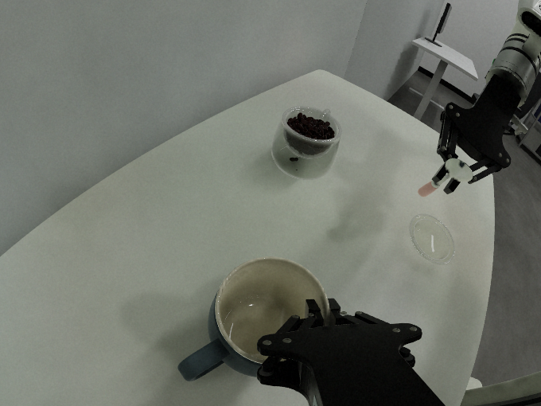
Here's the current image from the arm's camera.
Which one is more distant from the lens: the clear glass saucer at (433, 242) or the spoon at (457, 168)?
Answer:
clear glass saucer
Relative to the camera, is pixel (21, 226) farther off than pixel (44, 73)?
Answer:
yes
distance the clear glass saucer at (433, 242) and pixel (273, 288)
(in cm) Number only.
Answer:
29.0
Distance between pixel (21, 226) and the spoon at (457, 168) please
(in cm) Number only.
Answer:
53.1
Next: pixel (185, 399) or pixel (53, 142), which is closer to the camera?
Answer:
pixel (185, 399)
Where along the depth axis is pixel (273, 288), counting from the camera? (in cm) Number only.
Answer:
24.4
